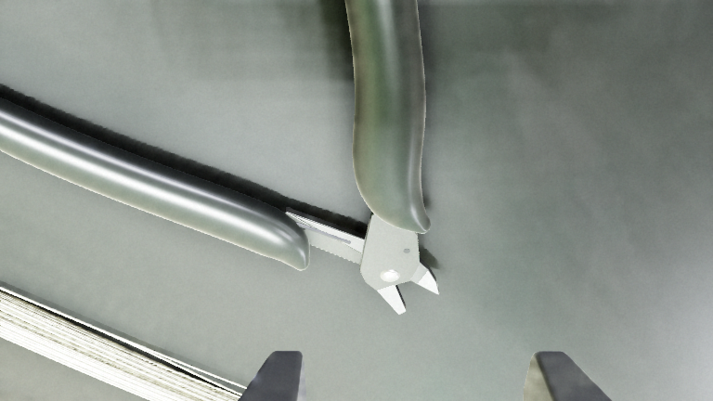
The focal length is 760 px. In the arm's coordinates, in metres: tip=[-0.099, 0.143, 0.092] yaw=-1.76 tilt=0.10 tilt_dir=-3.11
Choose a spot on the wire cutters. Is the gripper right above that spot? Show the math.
Wire cutters: at (369, 21)
Where the gripper would land: (393, 98)
Offset right in the image ≈ -0.004 m
Offset up in the image ≈ 0.016 m
Image right, in the arm's axes = (cos(yaw), sin(yaw)) = (cos(-1.76), sin(-1.76)) = (-0.188, -0.982)
Image up, in the arm's axes = (-sin(yaw), cos(yaw)) = (0.982, -0.188)
Move = offset right × image right + offset up × image up = -0.004 × (-0.188, -0.982) + 0.016 × (0.982, -0.188) = (0.016, 0.001) m
Target = tip + move = (-0.099, 0.143) + (0.016, 0.001) = (-0.083, 0.144) m
Distance to move = √(0.016² + 0.001²) = 0.016 m
Lined up (within 0.02 m)? 0.016 < 0.02, so yes
